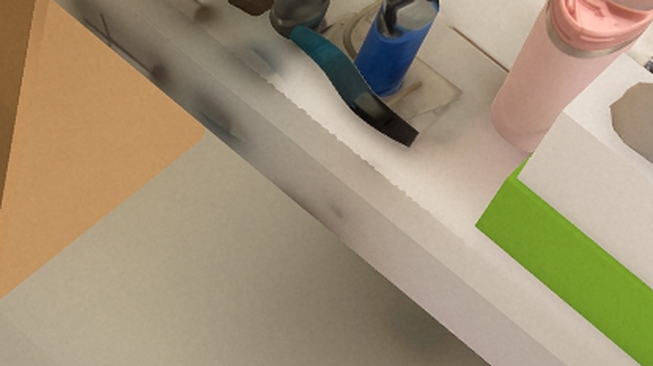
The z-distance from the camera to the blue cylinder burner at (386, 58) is 127.0 cm.
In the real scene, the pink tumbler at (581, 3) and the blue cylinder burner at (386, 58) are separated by 18.8 cm, point to point.
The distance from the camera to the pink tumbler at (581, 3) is 118.3 cm.
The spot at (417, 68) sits 135.0 cm from the camera.
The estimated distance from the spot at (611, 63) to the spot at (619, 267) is 18.6 cm.
